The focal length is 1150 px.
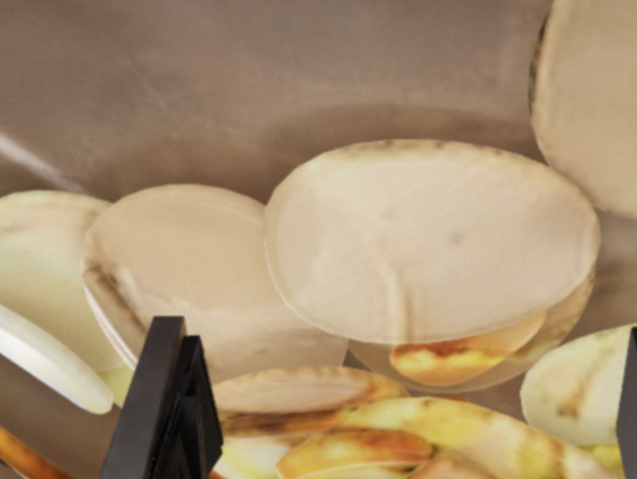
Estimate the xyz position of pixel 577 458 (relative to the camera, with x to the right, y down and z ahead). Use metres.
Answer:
(0.040, 0.034, 0.179)

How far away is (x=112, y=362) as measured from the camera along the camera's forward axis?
197 mm

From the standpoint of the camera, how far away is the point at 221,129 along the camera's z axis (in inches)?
6.70

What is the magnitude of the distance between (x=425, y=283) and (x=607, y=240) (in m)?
0.03

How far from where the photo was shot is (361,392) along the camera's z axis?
0.18 meters

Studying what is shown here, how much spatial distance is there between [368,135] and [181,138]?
1.11 inches

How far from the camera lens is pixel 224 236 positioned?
17.2 centimetres

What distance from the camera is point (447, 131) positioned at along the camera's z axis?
0.17m

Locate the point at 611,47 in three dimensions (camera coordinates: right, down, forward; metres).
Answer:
(0.038, -0.025, 0.148)

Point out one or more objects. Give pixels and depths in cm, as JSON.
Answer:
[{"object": "vegetable slice", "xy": [390, 272], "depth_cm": 16.9}]

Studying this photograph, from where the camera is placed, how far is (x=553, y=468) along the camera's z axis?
0.18 metres

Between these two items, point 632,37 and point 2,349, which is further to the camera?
point 2,349

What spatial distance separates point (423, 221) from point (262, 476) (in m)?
0.07

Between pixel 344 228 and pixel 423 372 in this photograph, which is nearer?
pixel 344 228

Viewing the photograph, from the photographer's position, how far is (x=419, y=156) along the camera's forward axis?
0.16 m

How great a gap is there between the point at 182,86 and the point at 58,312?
48 mm

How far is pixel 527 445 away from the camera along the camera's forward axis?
179 mm

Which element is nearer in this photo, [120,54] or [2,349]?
[120,54]
